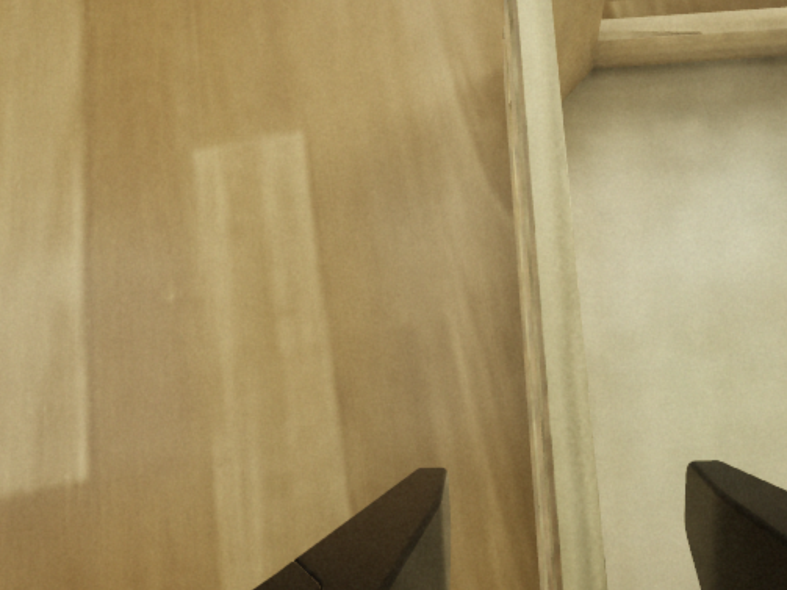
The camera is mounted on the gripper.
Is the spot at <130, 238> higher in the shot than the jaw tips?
Yes.
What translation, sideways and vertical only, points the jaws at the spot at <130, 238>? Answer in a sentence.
In the plane at right angles to the fingers, the tool must move to align with the spot at <130, 238> by 0.095 meters left and 0.020 meters up.
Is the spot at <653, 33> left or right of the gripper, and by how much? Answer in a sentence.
The lateral offset of the spot at <653, 33> from the gripper fingertips is 0.027 meters right.
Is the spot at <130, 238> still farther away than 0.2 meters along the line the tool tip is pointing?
No
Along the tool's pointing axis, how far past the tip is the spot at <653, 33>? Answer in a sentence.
Along where the gripper points, the separation between its tips and the spot at <653, 33> is 0.099 meters.
